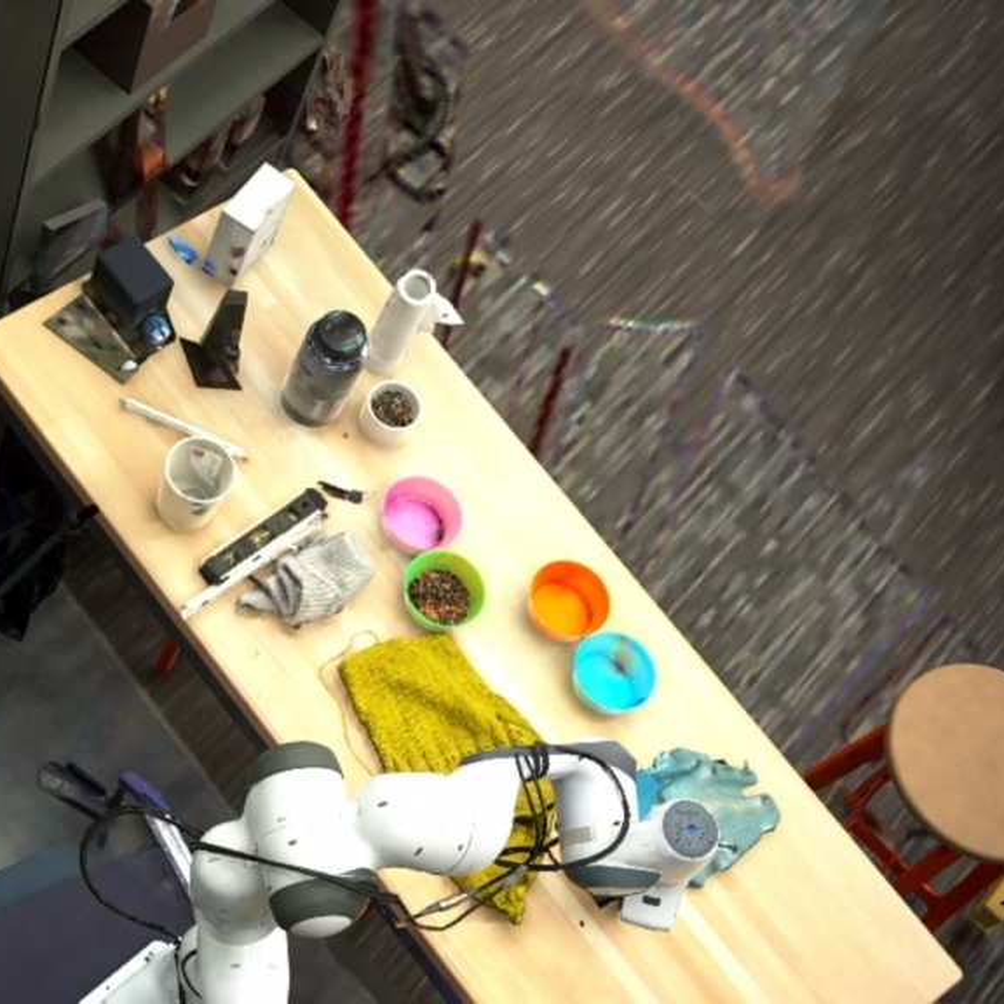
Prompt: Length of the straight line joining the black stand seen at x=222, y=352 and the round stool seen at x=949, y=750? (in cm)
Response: 134 centimetres

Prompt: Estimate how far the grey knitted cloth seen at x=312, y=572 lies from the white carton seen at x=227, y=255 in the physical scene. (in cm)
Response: 51 centimetres

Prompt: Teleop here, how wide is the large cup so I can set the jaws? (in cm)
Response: 10 centimetres

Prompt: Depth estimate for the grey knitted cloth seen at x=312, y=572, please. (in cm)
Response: 318 centimetres

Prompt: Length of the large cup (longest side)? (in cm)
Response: 14 centimetres

